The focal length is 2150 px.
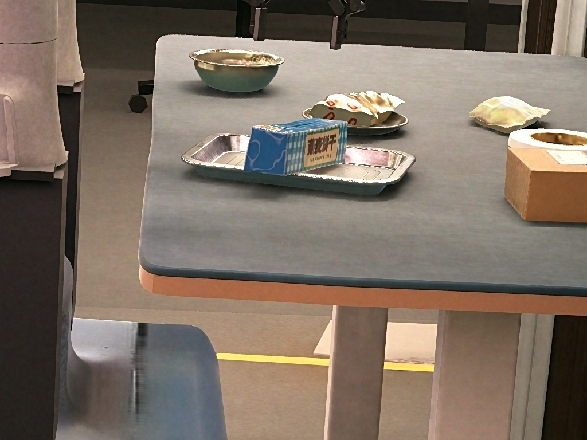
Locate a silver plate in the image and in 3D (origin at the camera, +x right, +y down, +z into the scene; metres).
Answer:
[399, 120], at (0.135, -0.127, 2.740)

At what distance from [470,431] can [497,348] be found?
9.5cm

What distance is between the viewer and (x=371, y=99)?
2.732 metres

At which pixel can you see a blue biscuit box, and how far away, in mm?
(313,134), 2390 mm

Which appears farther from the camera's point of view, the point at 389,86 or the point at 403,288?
the point at 389,86

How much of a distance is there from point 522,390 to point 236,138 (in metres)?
1.164

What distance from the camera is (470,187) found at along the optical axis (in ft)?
8.032

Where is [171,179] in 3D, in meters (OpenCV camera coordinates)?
(-0.135, -0.045, 2.391)

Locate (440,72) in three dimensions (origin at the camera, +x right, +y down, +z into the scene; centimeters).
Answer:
(21.6, -21.7, 316.2)

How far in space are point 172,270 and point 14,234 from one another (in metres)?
0.398

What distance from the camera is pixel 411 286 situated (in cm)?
204.9

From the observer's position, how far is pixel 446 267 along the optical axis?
6.901ft

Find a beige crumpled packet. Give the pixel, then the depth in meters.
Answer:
[503, 108], 2.770 meters

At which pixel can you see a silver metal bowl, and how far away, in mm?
(222, 73), 2875 mm

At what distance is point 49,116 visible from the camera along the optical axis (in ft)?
7.849

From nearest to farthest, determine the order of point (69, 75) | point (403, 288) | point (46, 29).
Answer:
point (403, 288)
point (46, 29)
point (69, 75)

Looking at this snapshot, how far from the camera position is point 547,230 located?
2.273 meters

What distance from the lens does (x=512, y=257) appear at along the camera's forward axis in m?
2.156

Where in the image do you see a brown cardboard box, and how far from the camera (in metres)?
[558,195], 2.300 metres

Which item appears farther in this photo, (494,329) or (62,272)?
(62,272)

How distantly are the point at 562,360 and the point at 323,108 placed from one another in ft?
3.225

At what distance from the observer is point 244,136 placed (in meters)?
2.545
